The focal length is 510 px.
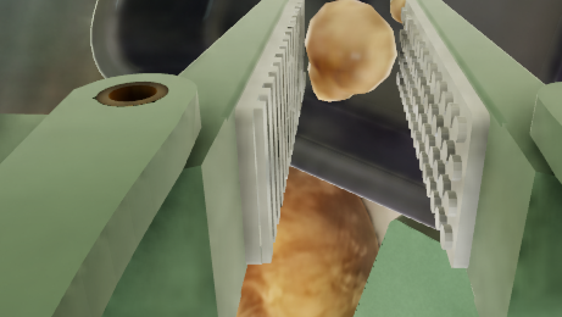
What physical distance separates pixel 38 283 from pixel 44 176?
0.42 inches

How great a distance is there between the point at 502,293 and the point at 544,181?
0.048ft

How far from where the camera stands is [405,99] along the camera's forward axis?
0.103 metres

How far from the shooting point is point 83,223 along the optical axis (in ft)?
0.097

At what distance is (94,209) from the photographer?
0.031m

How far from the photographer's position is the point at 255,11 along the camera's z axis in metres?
0.096

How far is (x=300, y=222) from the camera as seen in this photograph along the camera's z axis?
0.966 m

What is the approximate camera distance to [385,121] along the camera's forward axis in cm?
24.6

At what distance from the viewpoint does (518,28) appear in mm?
214

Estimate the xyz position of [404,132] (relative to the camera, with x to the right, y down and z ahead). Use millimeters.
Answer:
(60, -13, 237)

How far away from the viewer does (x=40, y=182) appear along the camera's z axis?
0.034 metres

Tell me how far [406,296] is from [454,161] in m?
0.794

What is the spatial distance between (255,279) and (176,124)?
31.13 inches

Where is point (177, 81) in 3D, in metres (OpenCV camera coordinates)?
(-0.009, -0.007, 0.049)

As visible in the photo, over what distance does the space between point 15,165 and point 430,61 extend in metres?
0.060

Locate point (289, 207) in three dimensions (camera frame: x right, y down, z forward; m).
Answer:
(0.022, 0.089, 0.968)

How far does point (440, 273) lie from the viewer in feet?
2.508
